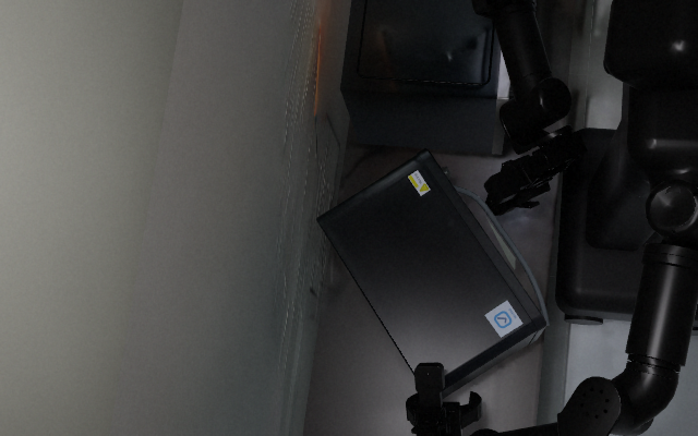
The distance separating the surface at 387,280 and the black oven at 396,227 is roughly 0.11 metres.
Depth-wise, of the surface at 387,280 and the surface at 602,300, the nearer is the surface at 387,280.
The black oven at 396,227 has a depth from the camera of 1.75 metres.
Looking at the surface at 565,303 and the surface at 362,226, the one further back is the surface at 565,303.
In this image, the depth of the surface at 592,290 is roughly 2.20 metres.
